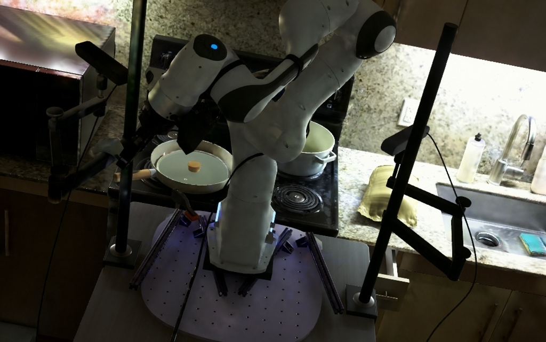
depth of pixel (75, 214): 8 feet.
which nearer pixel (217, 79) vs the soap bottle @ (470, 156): Pixel (217, 79).
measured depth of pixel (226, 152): 9 feet.
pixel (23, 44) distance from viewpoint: 8 feet.
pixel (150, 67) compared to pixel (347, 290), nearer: Pixel (150, 67).
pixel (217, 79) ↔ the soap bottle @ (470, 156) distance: 5 feet.
